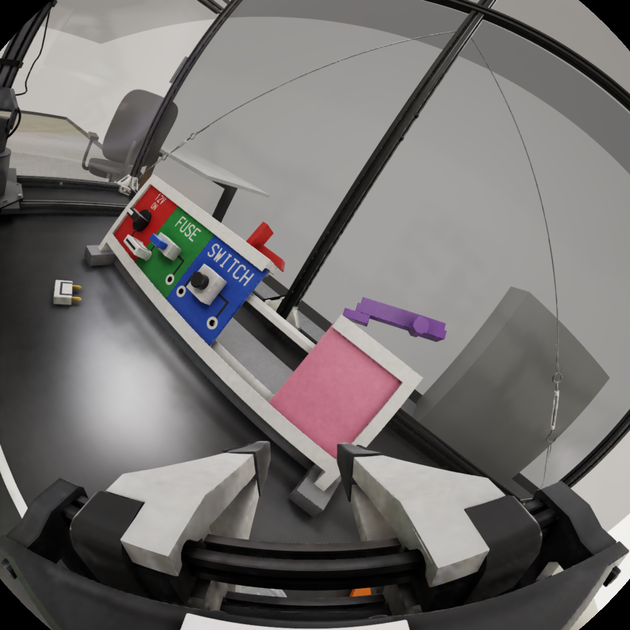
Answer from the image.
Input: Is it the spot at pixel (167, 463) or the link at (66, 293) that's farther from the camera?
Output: link at (66, 293)
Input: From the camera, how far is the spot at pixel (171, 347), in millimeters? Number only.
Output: 296
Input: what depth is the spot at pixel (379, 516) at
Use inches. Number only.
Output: 3.2
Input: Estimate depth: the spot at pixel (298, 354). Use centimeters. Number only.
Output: 43.5
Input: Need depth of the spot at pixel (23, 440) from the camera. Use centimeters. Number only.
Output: 11.4
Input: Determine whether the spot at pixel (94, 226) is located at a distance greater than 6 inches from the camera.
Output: Yes.
